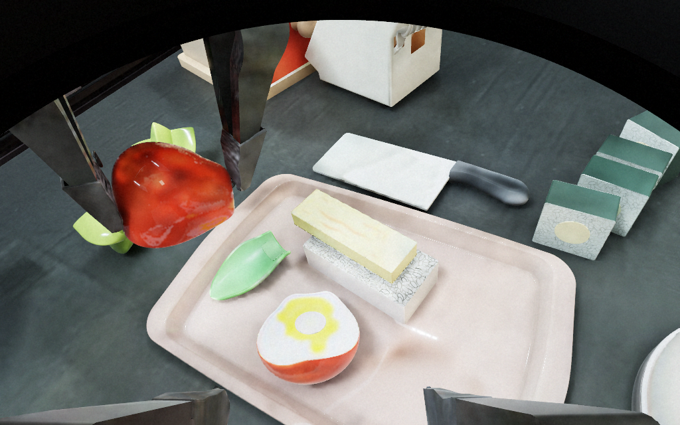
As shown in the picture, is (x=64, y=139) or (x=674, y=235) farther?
(x=674, y=235)

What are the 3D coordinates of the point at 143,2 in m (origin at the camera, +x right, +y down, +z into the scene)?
(-0.007, -0.008, 0.015)

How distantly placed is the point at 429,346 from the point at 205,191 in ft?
0.467

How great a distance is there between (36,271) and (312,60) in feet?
0.950

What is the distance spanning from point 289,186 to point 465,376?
176 mm

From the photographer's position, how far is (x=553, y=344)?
0.211 m

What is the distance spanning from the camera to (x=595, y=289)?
0.241m

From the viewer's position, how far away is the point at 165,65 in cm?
49.2

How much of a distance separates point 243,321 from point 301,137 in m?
0.176

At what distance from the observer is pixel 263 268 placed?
0.273m

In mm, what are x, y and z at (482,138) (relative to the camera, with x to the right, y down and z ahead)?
(114, -59, 338)

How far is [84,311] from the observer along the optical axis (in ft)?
0.905

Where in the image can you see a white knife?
(354, 168)

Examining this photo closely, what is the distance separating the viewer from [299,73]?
16.78 inches

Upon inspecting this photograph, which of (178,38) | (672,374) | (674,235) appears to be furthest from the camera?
(674,235)

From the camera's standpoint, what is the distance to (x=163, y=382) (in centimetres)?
23.7

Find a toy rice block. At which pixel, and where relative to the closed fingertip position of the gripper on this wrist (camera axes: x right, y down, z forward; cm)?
(342,269), offset (0.7, -3.0, 9.9)

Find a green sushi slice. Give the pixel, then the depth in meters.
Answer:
(568, 209), 0.235 meters

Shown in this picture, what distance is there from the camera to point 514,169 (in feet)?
1.021

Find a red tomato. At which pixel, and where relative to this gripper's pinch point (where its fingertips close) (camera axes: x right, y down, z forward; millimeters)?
[157, 189], offset (-69, -73, 26)

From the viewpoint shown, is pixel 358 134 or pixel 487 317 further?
pixel 358 134
